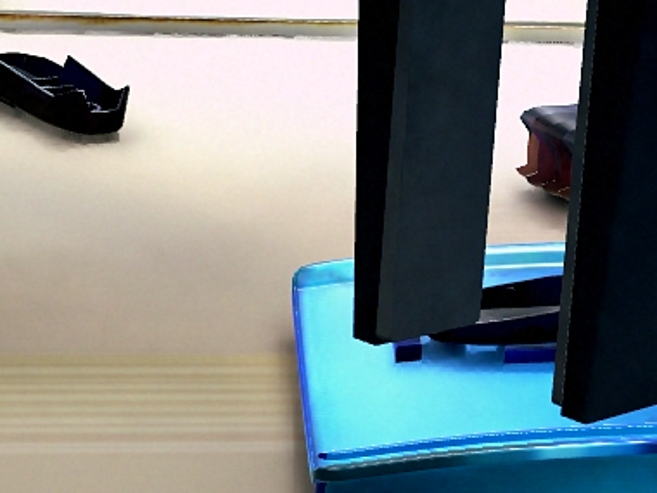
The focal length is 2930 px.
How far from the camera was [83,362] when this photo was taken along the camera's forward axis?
28.41 inches

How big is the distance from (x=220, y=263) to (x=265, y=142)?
0.470 feet

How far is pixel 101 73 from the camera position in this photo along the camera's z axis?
1.035 metres

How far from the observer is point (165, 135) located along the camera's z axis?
0.951m

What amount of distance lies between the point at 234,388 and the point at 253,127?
27.1cm

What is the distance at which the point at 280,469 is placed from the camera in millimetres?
656

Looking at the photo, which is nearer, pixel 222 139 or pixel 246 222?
pixel 246 222

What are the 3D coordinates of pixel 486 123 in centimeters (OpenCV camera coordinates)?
(2.4, -1.9, 44.5)

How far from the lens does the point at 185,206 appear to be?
868mm

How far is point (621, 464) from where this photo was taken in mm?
629

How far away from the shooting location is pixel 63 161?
0.912m

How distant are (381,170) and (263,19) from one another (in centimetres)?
67.8

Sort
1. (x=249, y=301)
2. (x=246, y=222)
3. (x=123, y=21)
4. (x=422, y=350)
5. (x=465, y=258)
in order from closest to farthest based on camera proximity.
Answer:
1. (x=465, y=258)
2. (x=422, y=350)
3. (x=249, y=301)
4. (x=246, y=222)
5. (x=123, y=21)

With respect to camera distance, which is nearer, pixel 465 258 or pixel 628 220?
pixel 628 220

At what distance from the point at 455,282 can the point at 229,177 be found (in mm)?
458

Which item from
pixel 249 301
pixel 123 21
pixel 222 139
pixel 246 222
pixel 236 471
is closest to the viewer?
pixel 236 471

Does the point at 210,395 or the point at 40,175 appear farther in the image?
the point at 40,175

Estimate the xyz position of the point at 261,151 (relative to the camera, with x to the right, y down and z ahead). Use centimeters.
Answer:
(-2.1, -3.0, 93.8)

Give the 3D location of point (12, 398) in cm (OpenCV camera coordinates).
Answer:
(-7.5, 3.6, 69.3)

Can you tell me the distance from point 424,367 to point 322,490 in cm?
6.4

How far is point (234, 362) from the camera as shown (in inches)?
28.66

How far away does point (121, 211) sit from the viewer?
0.858m
